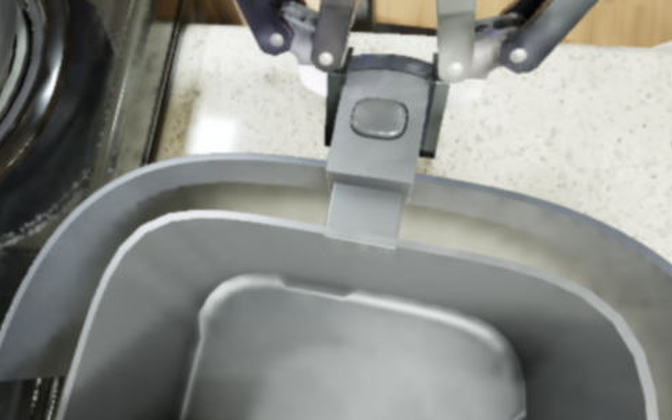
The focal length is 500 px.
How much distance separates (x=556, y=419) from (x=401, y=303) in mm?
92

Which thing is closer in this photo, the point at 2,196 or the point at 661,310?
the point at 661,310

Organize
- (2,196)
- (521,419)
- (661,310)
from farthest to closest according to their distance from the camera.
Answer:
(2,196) > (521,419) > (661,310)

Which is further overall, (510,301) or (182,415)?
(182,415)

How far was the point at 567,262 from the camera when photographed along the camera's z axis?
23.5 cm

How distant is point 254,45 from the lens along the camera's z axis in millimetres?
364

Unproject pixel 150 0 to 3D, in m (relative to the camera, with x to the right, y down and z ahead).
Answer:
(-0.119, -0.133, 0.309)

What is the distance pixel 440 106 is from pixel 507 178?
150 mm

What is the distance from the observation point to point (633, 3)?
4.196 ft

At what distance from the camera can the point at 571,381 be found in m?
0.23

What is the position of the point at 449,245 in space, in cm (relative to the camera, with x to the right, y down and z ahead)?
(6.2, 2.0, 29.7)

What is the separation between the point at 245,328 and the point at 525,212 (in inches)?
6.90

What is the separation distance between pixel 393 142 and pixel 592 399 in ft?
0.41

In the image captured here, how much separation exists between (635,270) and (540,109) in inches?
6.61

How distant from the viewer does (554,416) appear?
24.2 centimetres

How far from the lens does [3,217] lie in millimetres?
295

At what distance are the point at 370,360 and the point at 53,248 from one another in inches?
7.19

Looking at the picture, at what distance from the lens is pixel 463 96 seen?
19.8 cm

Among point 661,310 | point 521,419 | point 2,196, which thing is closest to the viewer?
point 661,310

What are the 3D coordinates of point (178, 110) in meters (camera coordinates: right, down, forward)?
(-0.117, -0.073, 0.357)

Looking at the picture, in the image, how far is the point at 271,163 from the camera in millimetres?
204

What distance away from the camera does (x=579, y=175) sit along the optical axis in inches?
13.02
